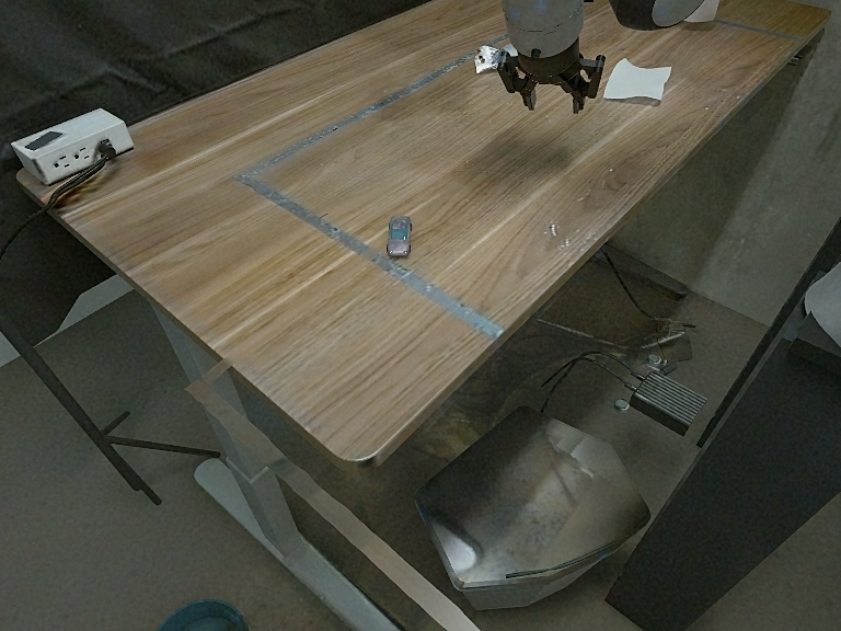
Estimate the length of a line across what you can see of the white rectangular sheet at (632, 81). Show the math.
Real size ≈ 9.5 cm
Edge pixels: (610, 77), (663, 87)
Size in pixels = √((663 - 610)² + (87 - 77)²) = 54 px
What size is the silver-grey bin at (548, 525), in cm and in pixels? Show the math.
Real size ≈ 40.5 cm
Edge pixels: (444, 566), (612, 447)
Size in pixels = √((612 - 444)² + (566 - 447)²) = 206 px
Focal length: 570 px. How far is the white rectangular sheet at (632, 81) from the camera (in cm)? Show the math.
Distance = focal length × real size / size in pixels = 570 × 9.5 / 54 = 100.3 cm
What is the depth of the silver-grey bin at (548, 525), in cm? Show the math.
Distance = focal length × real size / size in pixels = 570 × 40.5 / 206 = 112.1 cm
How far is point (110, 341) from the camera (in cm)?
177.5
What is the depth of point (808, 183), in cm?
149.0
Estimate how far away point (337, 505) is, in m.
0.49
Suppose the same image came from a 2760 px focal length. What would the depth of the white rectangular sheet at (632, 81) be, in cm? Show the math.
Distance = focal length × real size / size in pixels = 2760 × 9.5 / 54 = 485.6 cm
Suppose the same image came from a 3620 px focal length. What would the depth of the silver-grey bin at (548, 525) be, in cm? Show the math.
Distance = focal length × real size / size in pixels = 3620 × 40.5 / 206 = 711.7 cm
